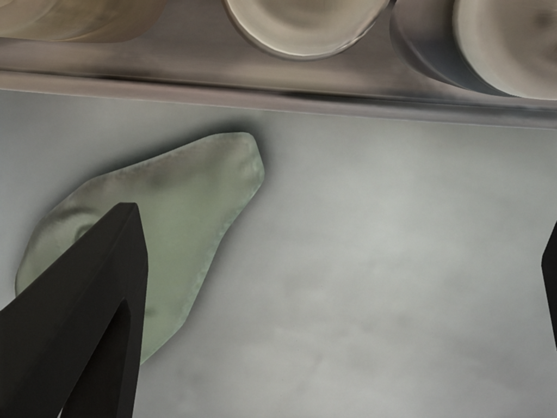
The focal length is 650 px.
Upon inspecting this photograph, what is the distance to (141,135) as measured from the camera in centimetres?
35.3

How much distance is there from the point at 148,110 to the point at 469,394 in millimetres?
247

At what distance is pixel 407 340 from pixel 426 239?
6.2cm

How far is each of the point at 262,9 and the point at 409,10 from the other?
0.111 meters

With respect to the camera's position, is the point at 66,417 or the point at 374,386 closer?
the point at 66,417

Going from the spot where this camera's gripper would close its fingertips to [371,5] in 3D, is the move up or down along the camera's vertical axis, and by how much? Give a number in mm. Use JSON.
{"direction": "up", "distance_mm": 60}

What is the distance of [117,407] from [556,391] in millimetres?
357

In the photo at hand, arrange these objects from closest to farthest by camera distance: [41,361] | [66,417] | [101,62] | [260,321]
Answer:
[41,361]
[66,417]
[101,62]
[260,321]

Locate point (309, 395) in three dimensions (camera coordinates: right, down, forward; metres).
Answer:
(0.018, 0.111, 0.389)

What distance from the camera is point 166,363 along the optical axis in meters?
0.386

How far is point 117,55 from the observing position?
29.9 centimetres

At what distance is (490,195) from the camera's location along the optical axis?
35.7cm

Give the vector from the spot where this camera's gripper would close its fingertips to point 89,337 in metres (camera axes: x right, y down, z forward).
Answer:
(-0.033, 0.012, -0.028)

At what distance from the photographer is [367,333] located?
1.241 ft

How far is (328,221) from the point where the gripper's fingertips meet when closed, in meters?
0.258

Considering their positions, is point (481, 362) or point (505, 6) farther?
point (481, 362)

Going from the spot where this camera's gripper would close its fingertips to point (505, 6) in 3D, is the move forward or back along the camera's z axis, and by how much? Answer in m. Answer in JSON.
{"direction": "forward", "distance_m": 0.076}

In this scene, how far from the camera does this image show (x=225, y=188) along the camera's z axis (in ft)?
1.083

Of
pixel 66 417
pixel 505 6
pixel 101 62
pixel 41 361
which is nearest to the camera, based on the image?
pixel 41 361

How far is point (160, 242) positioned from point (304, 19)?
0.586 feet

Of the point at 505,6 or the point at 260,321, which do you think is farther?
the point at 260,321

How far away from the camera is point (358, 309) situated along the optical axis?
0.375 m

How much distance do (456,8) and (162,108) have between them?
18.9cm

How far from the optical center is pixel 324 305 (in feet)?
1.229

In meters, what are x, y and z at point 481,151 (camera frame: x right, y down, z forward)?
(0.109, -0.031, 0.351)

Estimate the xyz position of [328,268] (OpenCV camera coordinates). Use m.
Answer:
(0.028, 0.033, 0.369)

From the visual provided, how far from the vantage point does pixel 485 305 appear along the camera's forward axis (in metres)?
0.373
